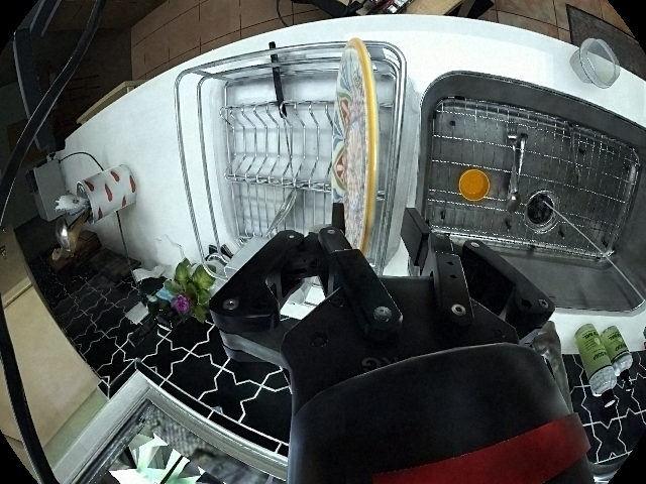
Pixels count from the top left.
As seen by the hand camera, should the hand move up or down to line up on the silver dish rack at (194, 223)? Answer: Down
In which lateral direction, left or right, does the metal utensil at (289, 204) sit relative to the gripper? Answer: Left
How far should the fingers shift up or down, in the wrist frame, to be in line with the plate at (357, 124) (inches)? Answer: Up: 2.0 inches
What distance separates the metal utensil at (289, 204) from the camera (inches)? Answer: 15.5 inches
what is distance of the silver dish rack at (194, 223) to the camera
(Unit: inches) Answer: 16.6 inches
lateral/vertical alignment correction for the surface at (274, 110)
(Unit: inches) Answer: Left: 5.0 inches; up: 2.4 inches
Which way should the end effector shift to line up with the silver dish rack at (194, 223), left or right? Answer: Left
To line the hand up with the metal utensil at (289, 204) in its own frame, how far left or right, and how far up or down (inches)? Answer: Left: 3.6 inches; down: 3.2 inches
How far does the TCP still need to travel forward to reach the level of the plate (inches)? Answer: 4.3 inches
